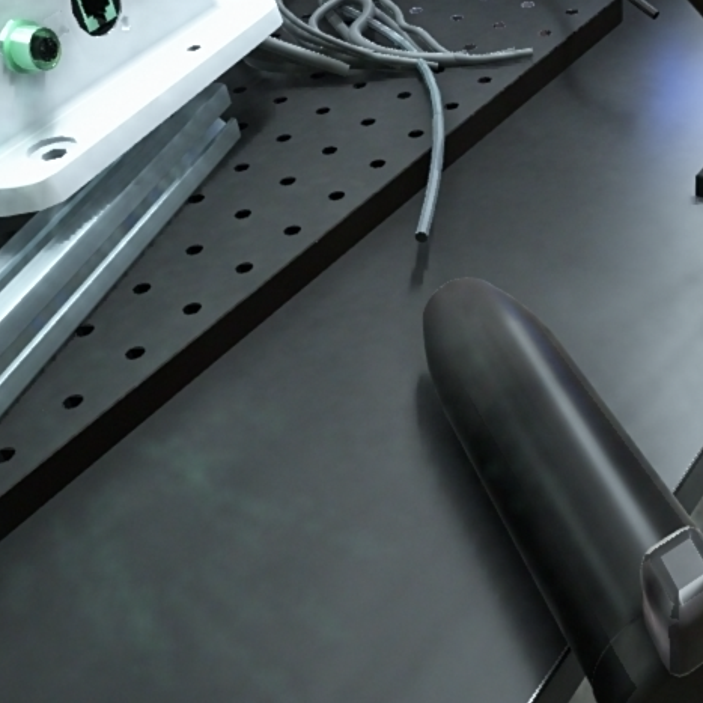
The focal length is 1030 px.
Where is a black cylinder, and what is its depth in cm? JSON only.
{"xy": [682, 687], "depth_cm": 20.7}
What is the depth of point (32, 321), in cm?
32.4
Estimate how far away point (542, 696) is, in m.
0.245
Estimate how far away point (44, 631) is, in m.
0.271
